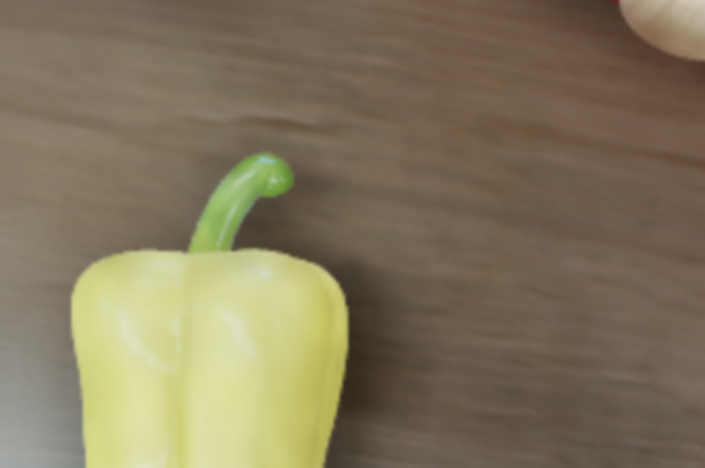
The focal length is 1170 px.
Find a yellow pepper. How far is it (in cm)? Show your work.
Location: (158, 352)
Endpoints: (79, 369), (345, 369)
Size in pixels = 345 - 79 = 266 px
Real size ≈ 4.6 cm
Distance = focal length * real size / size in pixels = 1170 * 4.6 / 266 = 20.2 cm
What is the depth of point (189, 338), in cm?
19.0
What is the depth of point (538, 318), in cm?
23.4
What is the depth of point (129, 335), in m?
0.190
